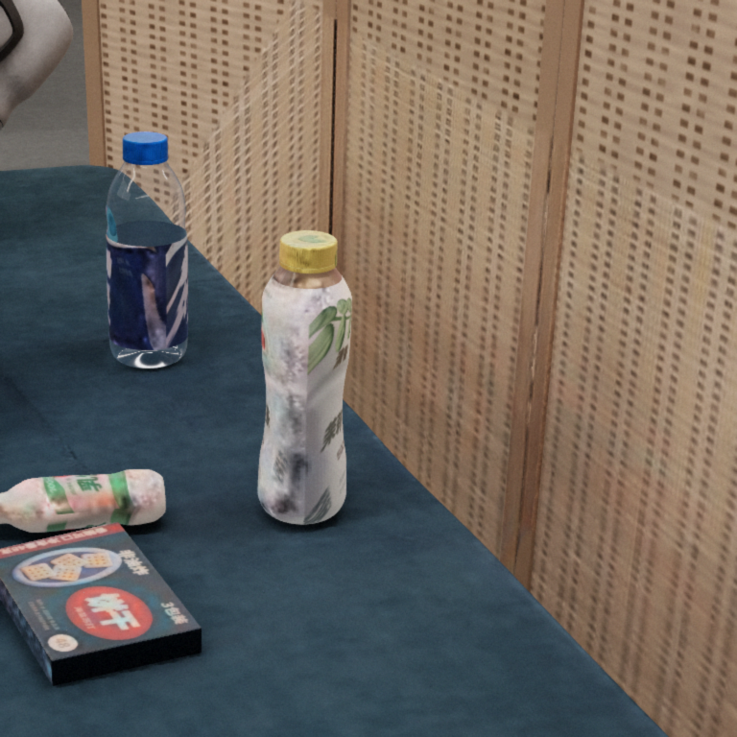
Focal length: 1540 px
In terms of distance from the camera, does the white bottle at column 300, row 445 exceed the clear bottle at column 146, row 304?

Nope.

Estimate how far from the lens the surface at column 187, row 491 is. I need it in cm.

Around 115.6 cm.

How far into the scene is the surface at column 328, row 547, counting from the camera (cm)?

I'd say 108.8 cm.

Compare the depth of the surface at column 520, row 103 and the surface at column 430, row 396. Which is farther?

I'd go with the surface at column 430, row 396.

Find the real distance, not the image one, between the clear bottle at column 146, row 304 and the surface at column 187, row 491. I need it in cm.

Around 23.2 cm, point to point.

